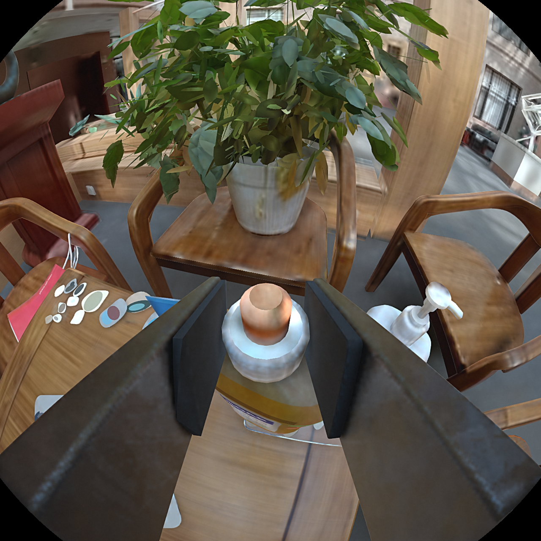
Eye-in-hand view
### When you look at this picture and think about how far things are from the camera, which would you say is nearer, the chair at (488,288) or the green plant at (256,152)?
The green plant.

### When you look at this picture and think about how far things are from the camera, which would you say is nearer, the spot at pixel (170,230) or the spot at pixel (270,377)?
The spot at pixel (270,377).

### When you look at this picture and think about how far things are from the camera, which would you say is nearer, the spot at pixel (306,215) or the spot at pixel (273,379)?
The spot at pixel (273,379).

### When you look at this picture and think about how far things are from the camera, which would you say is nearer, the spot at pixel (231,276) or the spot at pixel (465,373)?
The spot at pixel (465,373).

